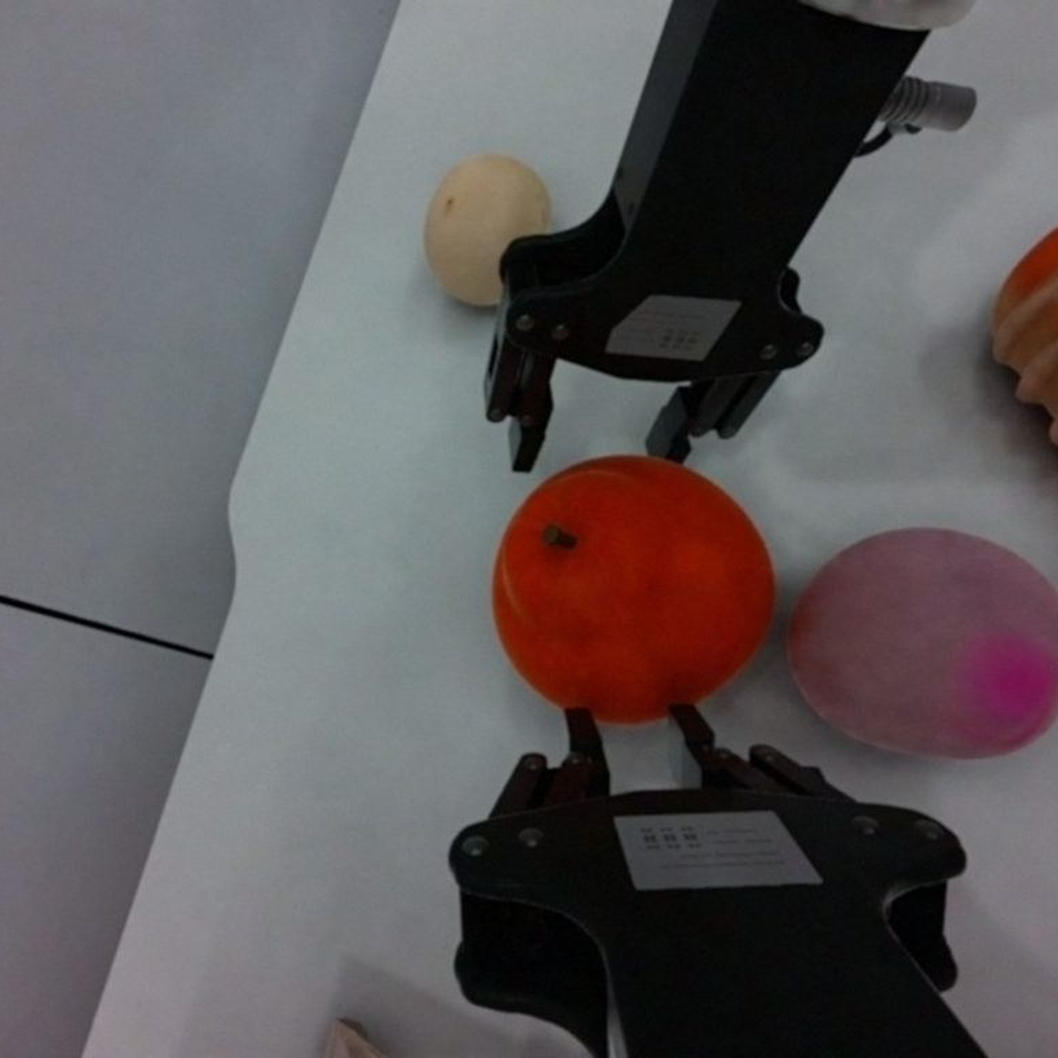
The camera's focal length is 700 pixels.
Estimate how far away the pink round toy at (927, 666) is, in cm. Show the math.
True size ≈ 5.9 cm
Opposite edges: (910, 754), (955, 530)
Size in the image = √((955 − 910)² + (754 − 530)²) = 228 px
Depth = focal length × true size ÷ size in the image = 700 × 5.9 ÷ 228 = 18.1 cm
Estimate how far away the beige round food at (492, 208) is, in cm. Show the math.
True size ≈ 6.1 cm
Opposite edges: (439, 284), (524, 163)
Size in the image = √((524 − 439)² + (284 − 163)²) = 148 px
Depth = focal length × true size ÷ size in the image = 700 × 6.1 ÷ 148 = 28.9 cm
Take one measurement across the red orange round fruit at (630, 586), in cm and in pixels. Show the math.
True size ≈ 8.2 cm
Opposite edges: (530, 687), (725, 491)
Size in the image = √((725 − 530)² + (687 − 491)²) = 276 px
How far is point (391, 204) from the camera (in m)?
0.377
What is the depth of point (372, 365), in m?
0.340
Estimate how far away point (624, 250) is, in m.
0.164
